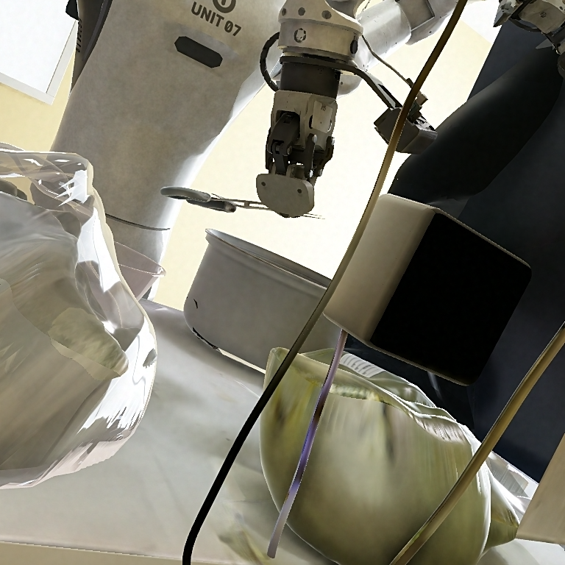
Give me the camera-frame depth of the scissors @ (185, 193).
70.2 centimeters
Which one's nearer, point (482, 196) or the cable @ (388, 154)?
The cable @ (388, 154)
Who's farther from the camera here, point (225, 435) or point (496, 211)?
Point (496, 211)
